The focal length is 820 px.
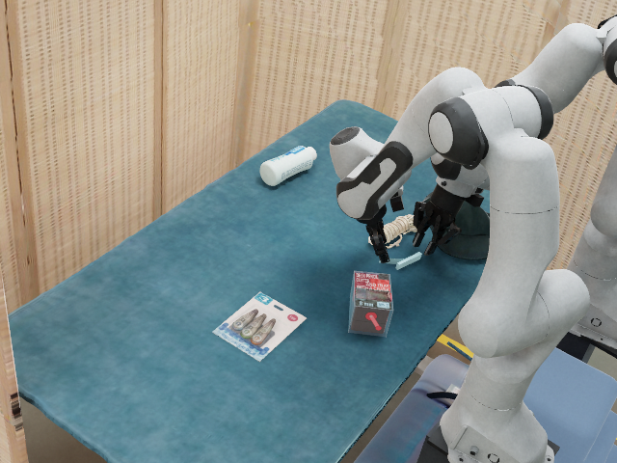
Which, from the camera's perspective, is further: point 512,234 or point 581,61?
point 581,61

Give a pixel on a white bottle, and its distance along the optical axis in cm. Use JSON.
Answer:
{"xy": [285, 164], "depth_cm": 214.6}

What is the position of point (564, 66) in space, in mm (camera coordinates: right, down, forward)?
(490, -317, 1568)

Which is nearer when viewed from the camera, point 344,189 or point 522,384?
point 522,384

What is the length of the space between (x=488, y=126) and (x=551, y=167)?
11.7 centimetres

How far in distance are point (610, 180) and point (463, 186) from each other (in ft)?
1.090

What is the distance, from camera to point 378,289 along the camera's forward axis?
1.773 m

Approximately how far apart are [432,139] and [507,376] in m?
0.436

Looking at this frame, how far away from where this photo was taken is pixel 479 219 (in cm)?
206.5

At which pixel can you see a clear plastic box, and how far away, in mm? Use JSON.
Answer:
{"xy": [364, 287], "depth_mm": 1773}

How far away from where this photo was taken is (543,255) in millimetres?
1304

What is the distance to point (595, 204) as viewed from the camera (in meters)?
1.659

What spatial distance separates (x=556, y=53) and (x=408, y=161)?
36.7cm

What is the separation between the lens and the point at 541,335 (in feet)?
4.432

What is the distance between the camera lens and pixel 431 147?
149.3cm

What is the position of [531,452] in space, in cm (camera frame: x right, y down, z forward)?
(40.8, 40.4, 149.5)

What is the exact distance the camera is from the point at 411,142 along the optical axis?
149.7 cm

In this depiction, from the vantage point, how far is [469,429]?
1507mm

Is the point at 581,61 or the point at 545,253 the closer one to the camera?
the point at 545,253
